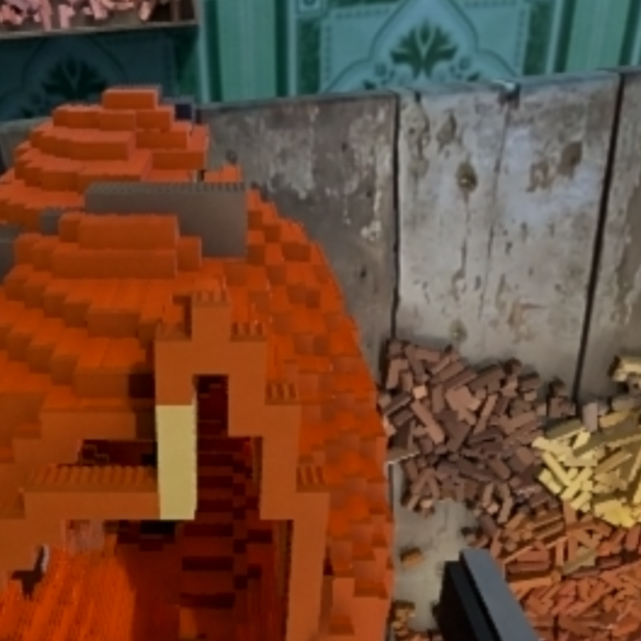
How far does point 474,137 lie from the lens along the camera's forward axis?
0.287 m

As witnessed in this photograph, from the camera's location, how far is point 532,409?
0.359 meters

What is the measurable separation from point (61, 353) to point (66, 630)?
0.654ft

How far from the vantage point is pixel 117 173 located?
166 millimetres

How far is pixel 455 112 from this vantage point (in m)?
0.280

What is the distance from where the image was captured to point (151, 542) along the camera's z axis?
32.3 cm

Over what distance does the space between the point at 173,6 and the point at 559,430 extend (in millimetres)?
431

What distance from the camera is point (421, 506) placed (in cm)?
37.8

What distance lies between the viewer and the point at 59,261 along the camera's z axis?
140 millimetres

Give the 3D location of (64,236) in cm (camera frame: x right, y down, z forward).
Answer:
(-6.7, -2.2, 14.6)

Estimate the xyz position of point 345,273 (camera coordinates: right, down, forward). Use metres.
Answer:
(0.009, -0.026, 0.309)

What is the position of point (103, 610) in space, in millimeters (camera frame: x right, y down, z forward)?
(-106, 134, 292)

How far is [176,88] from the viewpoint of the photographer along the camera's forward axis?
0.527 m

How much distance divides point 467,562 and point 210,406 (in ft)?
0.786

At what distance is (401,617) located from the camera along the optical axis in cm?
41.9
